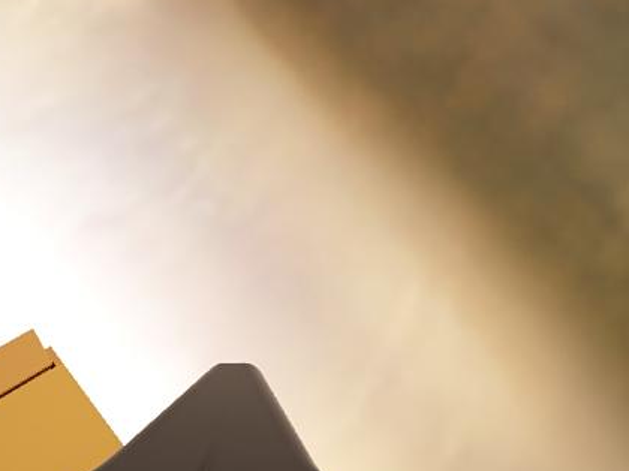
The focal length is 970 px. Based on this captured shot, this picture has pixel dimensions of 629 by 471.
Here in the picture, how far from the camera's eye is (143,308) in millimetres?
234

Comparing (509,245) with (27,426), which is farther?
(509,245)

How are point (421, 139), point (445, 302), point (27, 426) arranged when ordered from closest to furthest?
point (27, 426)
point (445, 302)
point (421, 139)

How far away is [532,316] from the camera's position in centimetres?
27.4

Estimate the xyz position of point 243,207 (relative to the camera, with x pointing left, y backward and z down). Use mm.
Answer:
(19, -259, -7)

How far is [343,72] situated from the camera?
0.295 m

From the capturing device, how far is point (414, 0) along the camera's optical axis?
0.322 m

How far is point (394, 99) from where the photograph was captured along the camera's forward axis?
29.7 centimetres

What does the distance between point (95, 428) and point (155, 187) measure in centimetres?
9.1

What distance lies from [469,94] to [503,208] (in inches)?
1.63

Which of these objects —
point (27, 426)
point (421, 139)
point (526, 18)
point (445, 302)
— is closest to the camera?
point (27, 426)

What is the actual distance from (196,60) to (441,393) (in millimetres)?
115

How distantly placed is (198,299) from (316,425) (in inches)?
1.67

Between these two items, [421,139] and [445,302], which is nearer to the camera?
[445,302]

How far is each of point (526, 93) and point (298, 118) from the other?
0.083 metres

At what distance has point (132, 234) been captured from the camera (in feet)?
0.798

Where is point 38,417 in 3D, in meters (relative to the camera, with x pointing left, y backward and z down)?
(0.049, -0.172, 0.033)

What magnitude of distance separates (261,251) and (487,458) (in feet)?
0.257

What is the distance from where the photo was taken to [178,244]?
246mm

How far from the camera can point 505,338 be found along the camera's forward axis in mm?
267

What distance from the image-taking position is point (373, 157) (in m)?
0.283

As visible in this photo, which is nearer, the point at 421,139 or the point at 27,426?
the point at 27,426

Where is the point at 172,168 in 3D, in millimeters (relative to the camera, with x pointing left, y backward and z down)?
(37, -257, -18)
